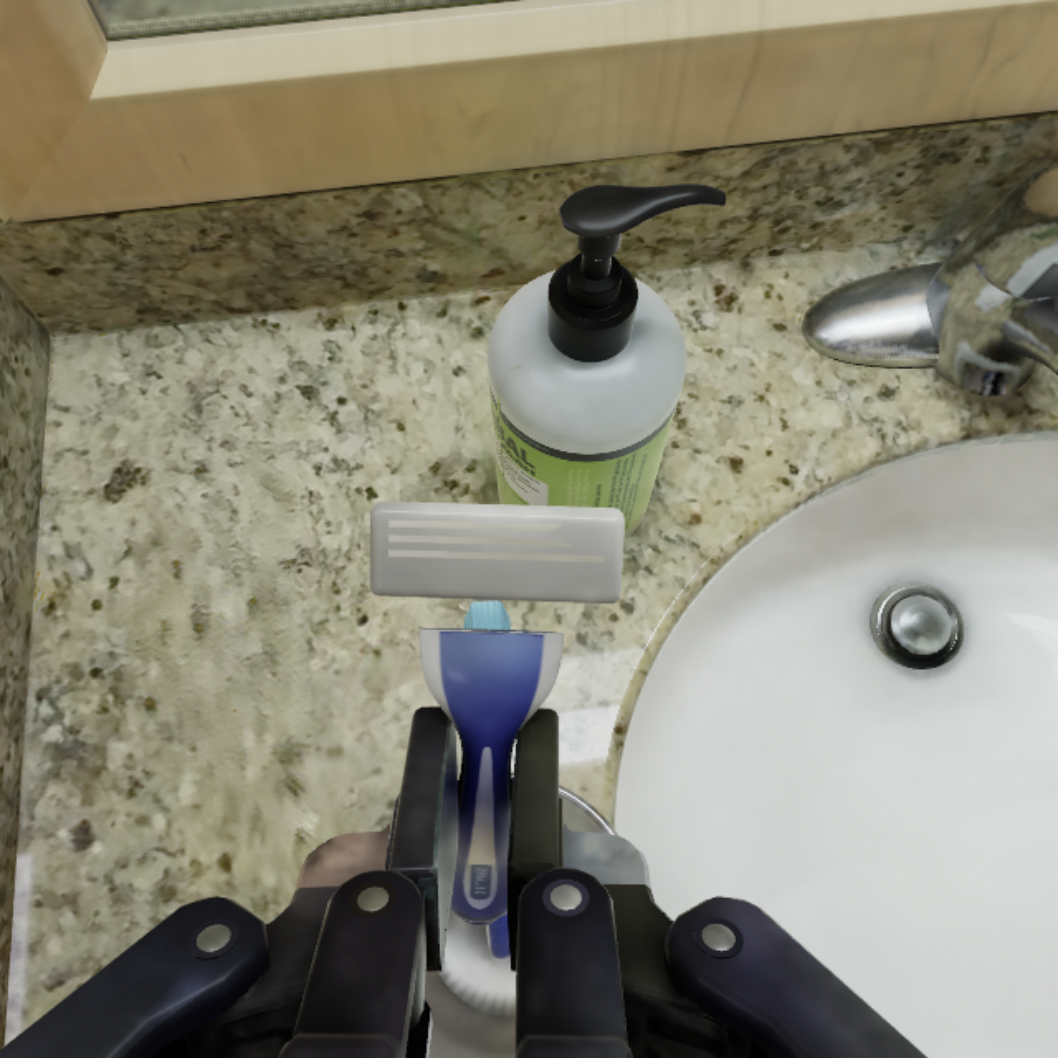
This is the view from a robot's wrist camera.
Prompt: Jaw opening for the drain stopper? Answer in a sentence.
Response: The drain stopper is roughly 35 millimeters across.

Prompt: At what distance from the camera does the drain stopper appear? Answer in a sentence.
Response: The drain stopper appears at a camera distance of 541 millimeters.

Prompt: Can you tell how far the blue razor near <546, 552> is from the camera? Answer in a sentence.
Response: The distance from the camera to the blue razor near <546, 552> is 139 millimeters.

